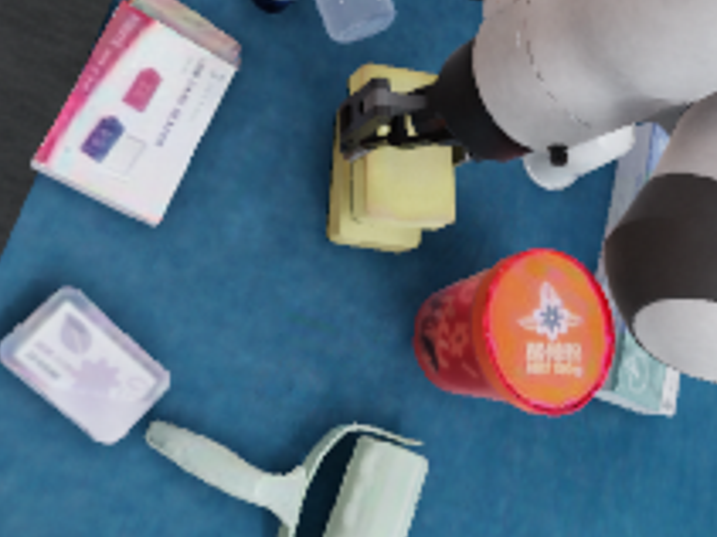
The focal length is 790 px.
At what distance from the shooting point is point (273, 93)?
0.61m

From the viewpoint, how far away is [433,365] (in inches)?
24.23

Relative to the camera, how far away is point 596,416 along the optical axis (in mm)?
711

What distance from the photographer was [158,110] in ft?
1.83

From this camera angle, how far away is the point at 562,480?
68.5 cm

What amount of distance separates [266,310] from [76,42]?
35.74 inches

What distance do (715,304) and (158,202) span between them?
0.38 meters

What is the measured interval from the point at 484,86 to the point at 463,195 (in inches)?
11.08

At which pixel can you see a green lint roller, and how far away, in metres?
(382, 508), 0.554 metres

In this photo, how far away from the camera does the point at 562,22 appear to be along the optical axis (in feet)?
1.15

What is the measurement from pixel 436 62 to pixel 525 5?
0.32 metres

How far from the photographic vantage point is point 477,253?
679mm

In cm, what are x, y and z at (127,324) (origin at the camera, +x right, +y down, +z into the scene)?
(-15.1, 3.6, 54.7)

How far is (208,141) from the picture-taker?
588 millimetres

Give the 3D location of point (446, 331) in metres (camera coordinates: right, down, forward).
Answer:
(0.067, 0.045, 0.584)

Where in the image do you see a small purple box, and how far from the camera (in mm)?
(62, 368), 498 mm
